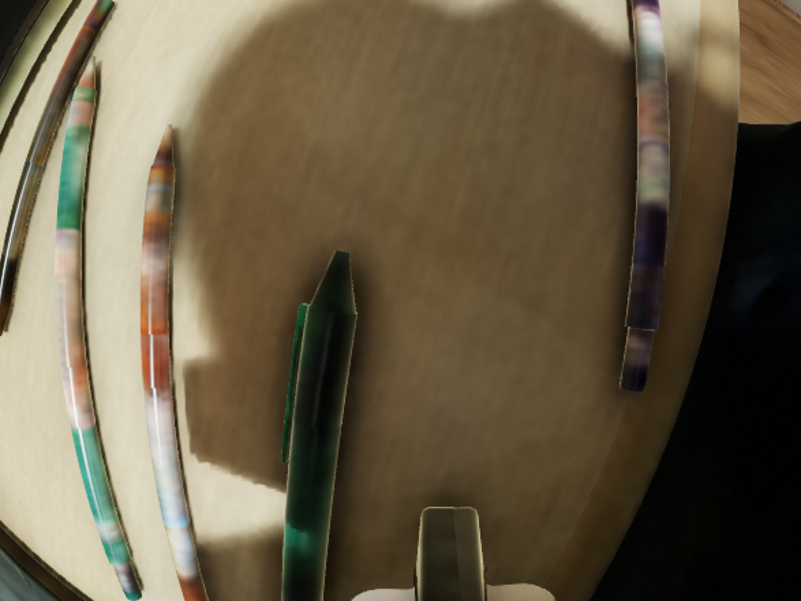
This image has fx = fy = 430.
how far do the fingers have to go forward to get to the dark pencil seen at (x=34, y=160)
Use cm. Just the number. -> 0.8
Need the vertical delta between the gripper's pointing axis and the banded pencil seen at (x=158, y=261) in end-effector coordinates. Use cm. -> 6.6 up
Give the distance from the end effector fingertips to the spot at (x=51, y=424). Use cm. Just the number. -> 13.7
Tell me the sideways distance I'd have to cover to line up with the multicoloured pencil seen at (x=639, y=313). Use cm. -> 4.7 to the right
If the end effector wanted to touch the spot at (x=511, y=107), how should it shift along each of its own axes? Use cm. -> 1.7 to the right, then 10.8 up, then 1.4 forward
What translation, sideways and vertical only, points the jaws at the dark pencil seen at (x=34, y=160)? Use cm. -> 14.0 to the left, then 10.0 up
What is the depth gap between the gripper fingertips and the multicoloured pencil seen at (x=639, y=313), along the approach direction only? Use cm. Just the number. -> 0.6
